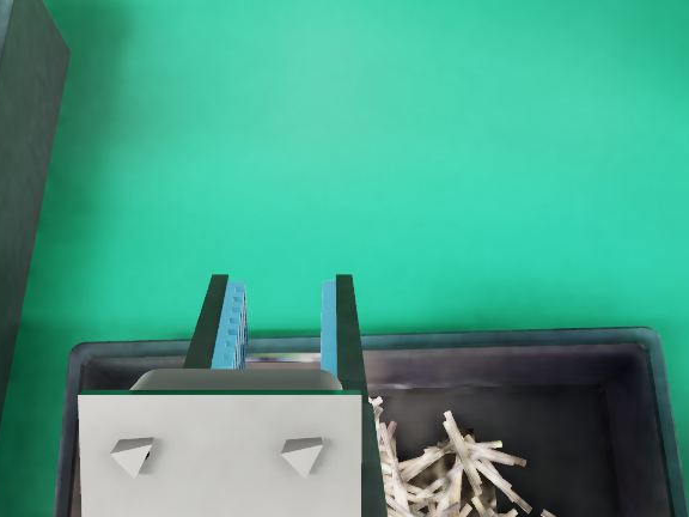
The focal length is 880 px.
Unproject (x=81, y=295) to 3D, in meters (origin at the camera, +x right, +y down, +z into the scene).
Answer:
(-0.095, 0.013, 0.316)

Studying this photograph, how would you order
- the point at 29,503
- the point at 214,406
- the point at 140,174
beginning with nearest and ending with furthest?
the point at 214,406, the point at 29,503, the point at 140,174

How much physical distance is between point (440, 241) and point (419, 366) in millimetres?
60

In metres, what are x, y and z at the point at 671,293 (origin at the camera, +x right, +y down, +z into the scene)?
(0.115, 0.012, 0.309)

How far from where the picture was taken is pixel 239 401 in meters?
0.084

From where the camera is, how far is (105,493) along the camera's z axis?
0.084 meters

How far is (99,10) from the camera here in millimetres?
362

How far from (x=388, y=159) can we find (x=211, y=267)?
78 millimetres

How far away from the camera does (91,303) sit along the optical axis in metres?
0.315

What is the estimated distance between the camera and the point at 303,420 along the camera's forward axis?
8.4 cm

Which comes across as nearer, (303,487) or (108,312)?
(303,487)

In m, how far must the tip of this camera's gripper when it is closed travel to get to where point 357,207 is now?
0.135

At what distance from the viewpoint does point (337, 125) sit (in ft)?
1.111

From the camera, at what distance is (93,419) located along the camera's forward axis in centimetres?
8.3

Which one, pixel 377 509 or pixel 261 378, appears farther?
pixel 377 509

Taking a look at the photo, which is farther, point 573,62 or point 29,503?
point 573,62

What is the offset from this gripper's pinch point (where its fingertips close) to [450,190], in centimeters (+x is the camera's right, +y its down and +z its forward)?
(5.3, -3.6, 13.2)

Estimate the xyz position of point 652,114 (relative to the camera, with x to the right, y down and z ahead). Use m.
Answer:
(0.117, -0.055, 0.336)

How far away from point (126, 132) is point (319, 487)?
0.912ft

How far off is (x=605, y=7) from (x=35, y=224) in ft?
0.783

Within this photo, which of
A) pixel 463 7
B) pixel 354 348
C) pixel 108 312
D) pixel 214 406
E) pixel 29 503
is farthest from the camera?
pixel 463 7

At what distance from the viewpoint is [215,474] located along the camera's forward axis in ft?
0.276

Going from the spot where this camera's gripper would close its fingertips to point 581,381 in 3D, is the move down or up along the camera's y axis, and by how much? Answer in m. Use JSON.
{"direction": "down", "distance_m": 0.029}

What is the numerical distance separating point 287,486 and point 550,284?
24.1 centimetres

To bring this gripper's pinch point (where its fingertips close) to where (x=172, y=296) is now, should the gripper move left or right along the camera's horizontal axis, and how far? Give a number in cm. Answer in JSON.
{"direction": "left", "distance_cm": 4.8}

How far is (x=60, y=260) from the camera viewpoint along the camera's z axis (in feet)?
1.054

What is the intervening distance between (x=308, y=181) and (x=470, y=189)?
6.1cm
